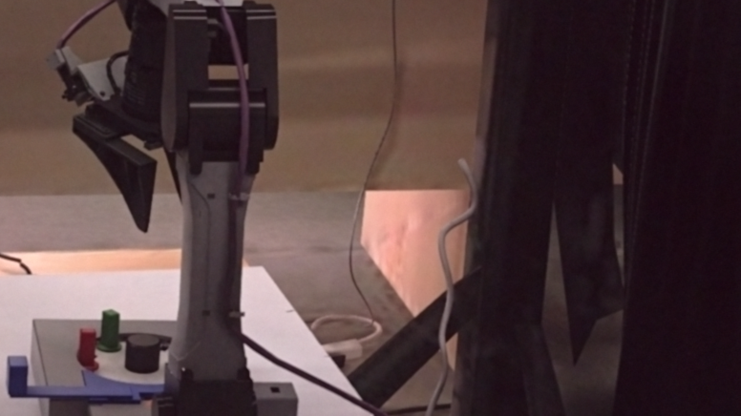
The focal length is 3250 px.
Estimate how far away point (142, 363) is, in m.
3.101
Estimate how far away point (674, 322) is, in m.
4.131
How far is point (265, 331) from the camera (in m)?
3.325
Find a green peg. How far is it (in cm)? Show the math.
Pixel: (110, 346)
Edges: (108, 309), (108, 352)
Size in the image = 352 - 309 = 43 px
Physical size: about 4.2 cm
Distance = focal length * physical size / size in the image = 3250 * 4.2 / 43 = 317.4 cm
